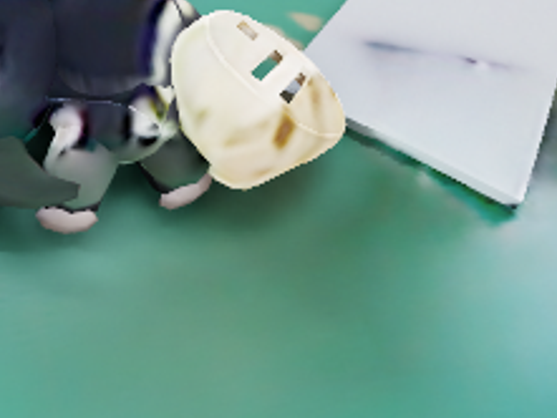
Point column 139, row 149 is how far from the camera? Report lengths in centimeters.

21.5 centimetres from the camera.

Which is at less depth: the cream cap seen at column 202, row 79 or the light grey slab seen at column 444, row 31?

The cream cap is closest.

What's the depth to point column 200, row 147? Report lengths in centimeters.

Close to 22.3 centimetres.

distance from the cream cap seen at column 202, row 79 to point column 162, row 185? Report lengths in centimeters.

That's roughly 3.3 centimetres.

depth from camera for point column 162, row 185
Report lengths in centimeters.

22.1 centimetres, roughly.

